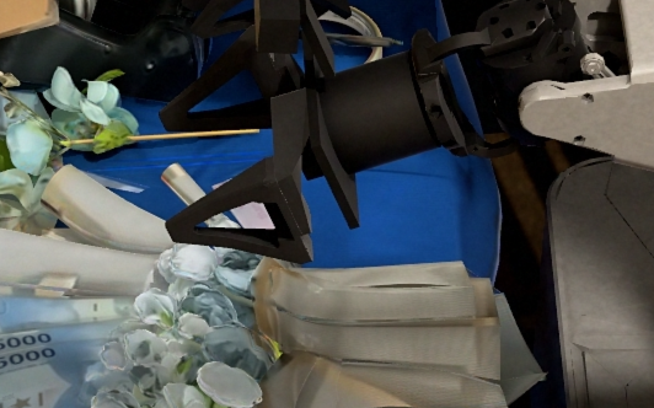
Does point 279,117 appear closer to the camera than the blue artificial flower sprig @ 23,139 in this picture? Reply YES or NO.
YES

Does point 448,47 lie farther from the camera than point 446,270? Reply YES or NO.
NO

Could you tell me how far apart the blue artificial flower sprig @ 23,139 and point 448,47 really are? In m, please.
approx 0.68 metres

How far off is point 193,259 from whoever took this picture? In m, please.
The camera is 3.15 metres from point 193,259.

